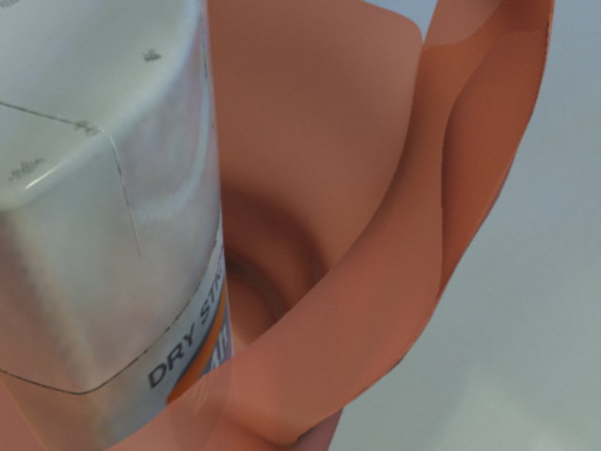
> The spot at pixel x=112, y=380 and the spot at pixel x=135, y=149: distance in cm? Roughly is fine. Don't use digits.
Four centimetres
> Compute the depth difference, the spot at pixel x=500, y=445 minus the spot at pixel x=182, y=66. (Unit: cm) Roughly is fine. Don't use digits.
Ten centimetres
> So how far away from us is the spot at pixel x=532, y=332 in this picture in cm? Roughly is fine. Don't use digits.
Twenty-one centimetres
